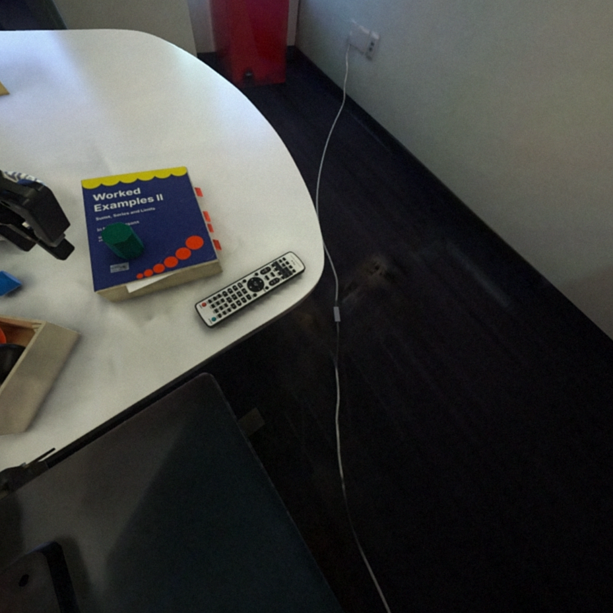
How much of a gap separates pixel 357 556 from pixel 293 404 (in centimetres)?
56.8

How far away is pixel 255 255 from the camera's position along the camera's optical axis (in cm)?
44.5

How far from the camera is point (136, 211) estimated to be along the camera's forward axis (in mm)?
383

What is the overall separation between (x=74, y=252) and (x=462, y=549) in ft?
5.233

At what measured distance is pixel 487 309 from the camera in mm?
1467

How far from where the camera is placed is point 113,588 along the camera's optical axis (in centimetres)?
16.1

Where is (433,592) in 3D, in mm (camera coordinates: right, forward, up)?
(468, 925, -1047)

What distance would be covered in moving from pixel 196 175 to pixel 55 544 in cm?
57.4

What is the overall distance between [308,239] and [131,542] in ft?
1.518

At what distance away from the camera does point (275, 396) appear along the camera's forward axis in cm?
105.8

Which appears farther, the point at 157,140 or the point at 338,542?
the point at 338,542

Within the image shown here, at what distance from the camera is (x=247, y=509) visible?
0.620ft

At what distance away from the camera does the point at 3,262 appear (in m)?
0.353

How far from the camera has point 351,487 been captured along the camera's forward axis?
3.249 feet

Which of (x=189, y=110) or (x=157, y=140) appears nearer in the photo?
(x=157, y=140)

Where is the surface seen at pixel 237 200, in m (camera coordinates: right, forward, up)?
(-0.153, 0.487, 0.239)
